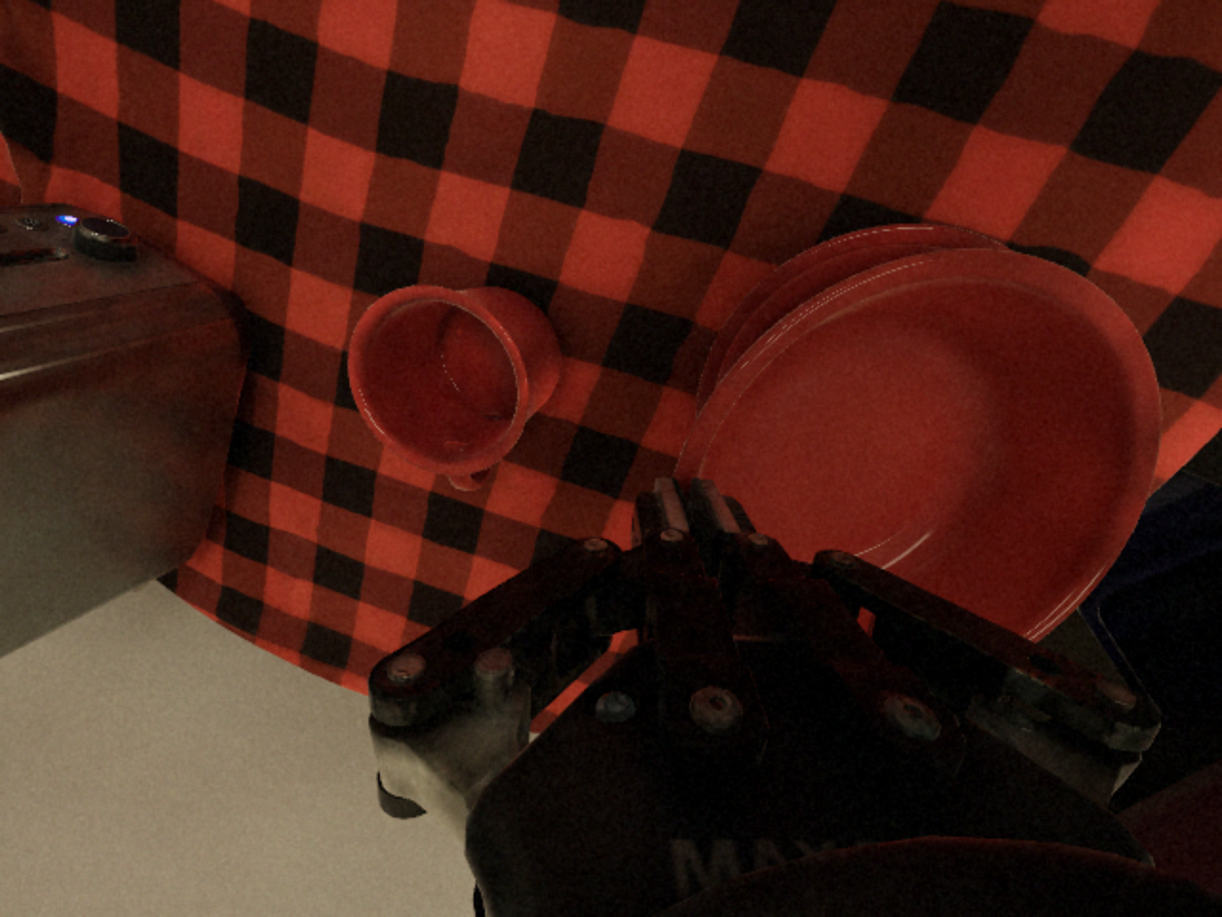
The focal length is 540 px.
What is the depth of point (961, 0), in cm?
23.0
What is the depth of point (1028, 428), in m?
0.20
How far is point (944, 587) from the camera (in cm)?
22.4
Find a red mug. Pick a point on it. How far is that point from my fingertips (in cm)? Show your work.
Where the fingertips would meet: at (680, 506), depth ≈ 17.1 cm
Red mug: at (421, 400), depth ≈ 30.7 cm
Forward = object depth − fingertip depth = 30.7 − 17.1 = 13.6 cm
Right of the fingertips ≈ -13.0 cm
Down from the fingertips ≈ -4.8 cm
Total distance = √(forward² + right² + down²) = √(13.6² + (-13.0)² + (-4.8)²) = 19.4 cm
